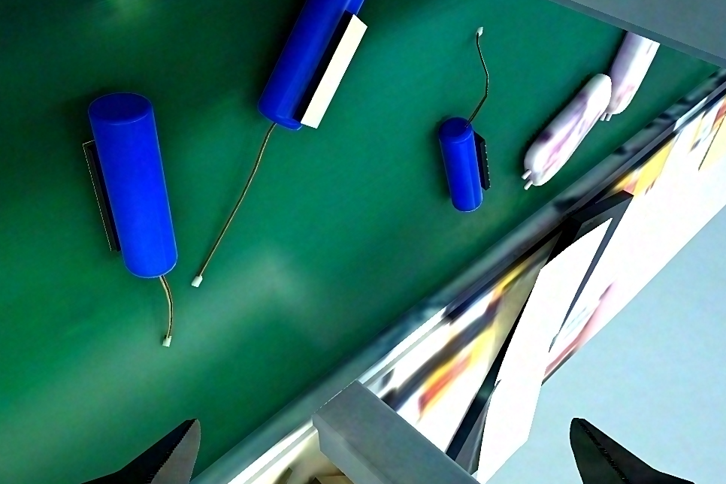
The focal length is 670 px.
Prompt: Does the end effector need a leftward or rightward shift to align with the rounded capsule at [558, 137]? Tell me briefly.
Response: For alignment with the rounded capsule at [558, 137], the direction of travel is right.

Prompt: After a 700 millimetres push forward along its pointing axis, is the end effector still shy of the rounded capsule at [558, 137]?
Response: no

Prompt: How far must the end effector move forward until its tips are level with the spot at pixel [397, 29] (millimeters)? Tell me briefly.
Response: The gripper's remaining advance to be level with the spot at pixel [397, 29] is 188 millimetres.

Prompt: would 100 millimetres of forward travel leave the gripper short of the spot at pixel [397, 94]
Response: yes

